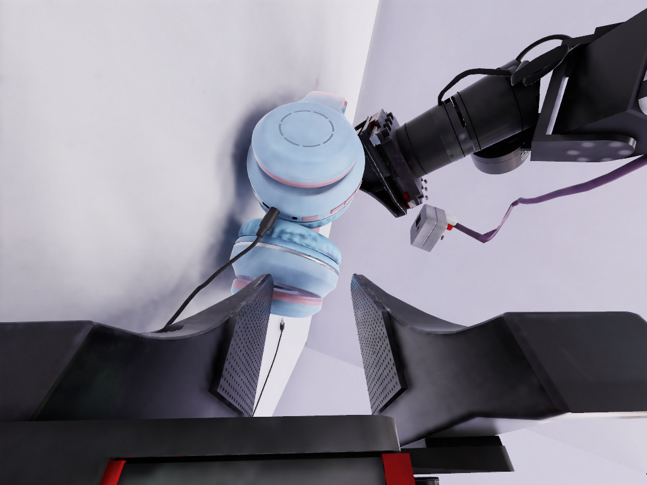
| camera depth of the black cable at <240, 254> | 0.15 metres |
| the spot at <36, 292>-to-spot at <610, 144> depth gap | 0.09 metres |
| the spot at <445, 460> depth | 0.06 metres |
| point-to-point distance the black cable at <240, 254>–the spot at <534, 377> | 0.14 metres |
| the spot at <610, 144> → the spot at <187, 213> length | 0.27 metres |
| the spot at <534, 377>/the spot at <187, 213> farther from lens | the spot at <187, 213> |
